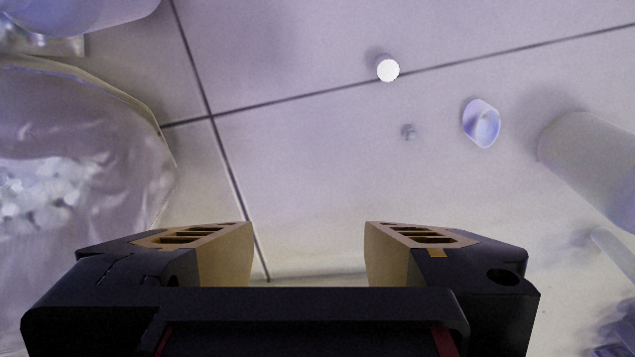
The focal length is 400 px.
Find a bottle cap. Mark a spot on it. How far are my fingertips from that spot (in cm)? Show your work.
Where the fingertips would meet: pixel (308, 236), depth ≈ 15.1 cm
Bottle cap: pixel (483, 120), depth ≈ 30.2 cm
Forward = object depth - fingertip depth = 30.2 - 15.1 = 15.1 cm
Right of the fingertips ≈ 12.9 cm
Down from the fingertips ≈ -6.6 cm
Distance = sqrt(forward^2 + right^2 + down^2) = sqrt(15.1^2 + 12.9^2 + (-6.6)^2) = 20.9 cm
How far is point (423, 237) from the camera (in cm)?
10.4
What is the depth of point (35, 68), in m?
0.295
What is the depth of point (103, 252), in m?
0.083
